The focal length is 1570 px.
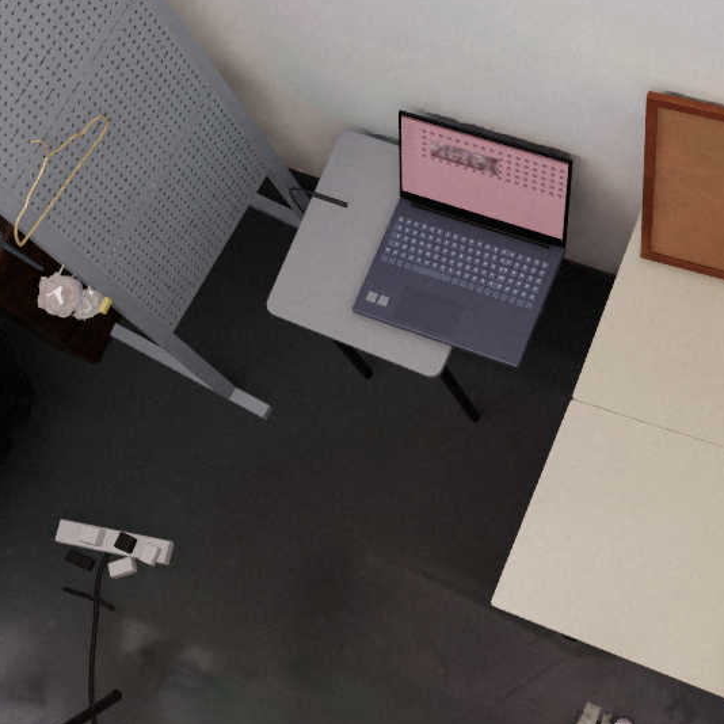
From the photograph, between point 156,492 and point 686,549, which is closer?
point 686,549

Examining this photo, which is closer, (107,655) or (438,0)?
(438,0)

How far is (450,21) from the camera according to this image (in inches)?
103.01

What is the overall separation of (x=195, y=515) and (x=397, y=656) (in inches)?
23.45

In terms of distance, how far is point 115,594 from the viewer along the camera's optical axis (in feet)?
12.281

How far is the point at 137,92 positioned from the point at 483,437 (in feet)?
4.079

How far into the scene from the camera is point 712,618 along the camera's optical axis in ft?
8.689

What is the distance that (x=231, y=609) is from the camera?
3664 millimetres

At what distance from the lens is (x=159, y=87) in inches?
114.24

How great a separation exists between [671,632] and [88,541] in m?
1.573

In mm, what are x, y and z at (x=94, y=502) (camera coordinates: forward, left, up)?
(3825, 653, -341)

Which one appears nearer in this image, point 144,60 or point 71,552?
point 144,60

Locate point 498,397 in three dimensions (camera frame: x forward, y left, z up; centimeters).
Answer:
(365.3, -31.6, -8.2)

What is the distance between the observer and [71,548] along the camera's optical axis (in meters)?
3.805

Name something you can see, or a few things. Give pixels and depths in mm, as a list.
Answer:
- laptop (468, 288): 3089 mm

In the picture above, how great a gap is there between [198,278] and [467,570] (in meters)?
0.893

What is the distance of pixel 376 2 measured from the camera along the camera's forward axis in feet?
8.757

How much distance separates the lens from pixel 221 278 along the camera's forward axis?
3.915m
